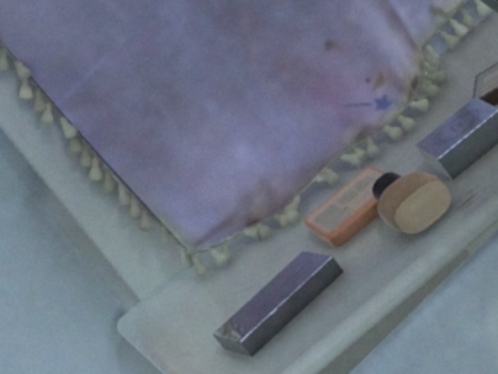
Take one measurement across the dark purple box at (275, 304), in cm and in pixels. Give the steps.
Real size ≈ 11.1 cm
Edge pixels: (227, 350), (329, 255)
Size in pixels = √((329 - 227)² + (350 - 255)²) = 139 px
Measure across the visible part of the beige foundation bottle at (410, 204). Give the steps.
Real size ≈ 5.3 cm
Edge pixels: (390, 225), (438, 177)
Size in pixels = √((438 - 390)² + (225 - 177)²) = 68 px
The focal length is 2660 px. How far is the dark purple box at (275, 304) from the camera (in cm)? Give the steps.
Depth = focal length × real size / size in pixels = 2660 × 11.1 / 139 = 212.4 cm
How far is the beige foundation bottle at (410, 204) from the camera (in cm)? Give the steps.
Depth = focal length × real size / size in pixels = 2660 × 5.3 / 68 = 207.3 cm
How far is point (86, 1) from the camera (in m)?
2.248
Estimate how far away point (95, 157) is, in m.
2.302
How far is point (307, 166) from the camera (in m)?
2.297
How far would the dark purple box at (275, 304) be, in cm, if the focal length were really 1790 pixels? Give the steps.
Depth = focal length × real size / size in pixels = 1790 × 11.1 / 139 = 142.9 cm
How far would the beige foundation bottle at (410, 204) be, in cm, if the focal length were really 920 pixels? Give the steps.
Depth = focal length × real size / size in pixels = 920 × 5.3 / 68 = 71.7 cm
